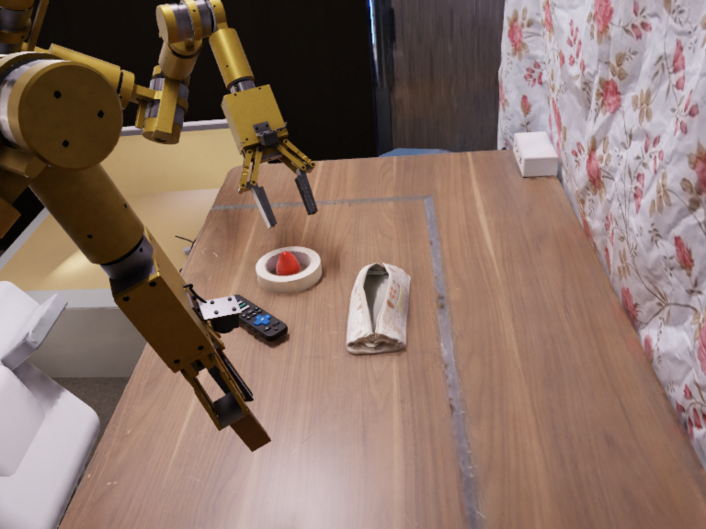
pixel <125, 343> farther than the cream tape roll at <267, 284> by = 1.100 meters
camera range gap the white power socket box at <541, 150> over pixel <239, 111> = 0.318 meters
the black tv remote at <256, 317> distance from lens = 1.058 meters
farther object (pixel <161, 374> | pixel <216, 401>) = pixel <161, 374>
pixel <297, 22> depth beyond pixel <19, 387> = 1.475 meters
